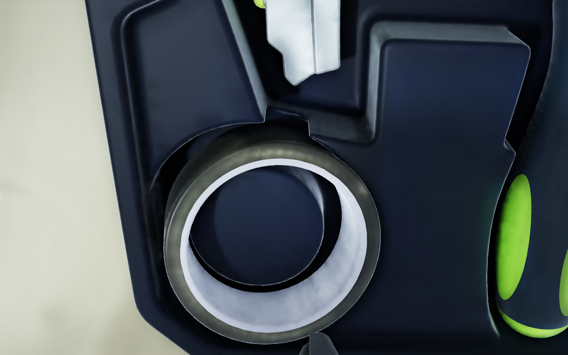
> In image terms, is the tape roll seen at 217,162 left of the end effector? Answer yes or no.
yes
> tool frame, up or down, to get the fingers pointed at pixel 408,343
down
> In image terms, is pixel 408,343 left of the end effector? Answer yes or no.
no
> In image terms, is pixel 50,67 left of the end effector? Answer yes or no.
yes
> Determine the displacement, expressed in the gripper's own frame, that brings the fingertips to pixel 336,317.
right 0.6 centimetres, down 1.4 centimetres, forward 3.1 centimetres
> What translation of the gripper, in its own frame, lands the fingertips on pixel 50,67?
left 7.1 centimetres, up 3.7 centimetres, forward 6.8 centimetres
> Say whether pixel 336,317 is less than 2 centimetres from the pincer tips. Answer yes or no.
no
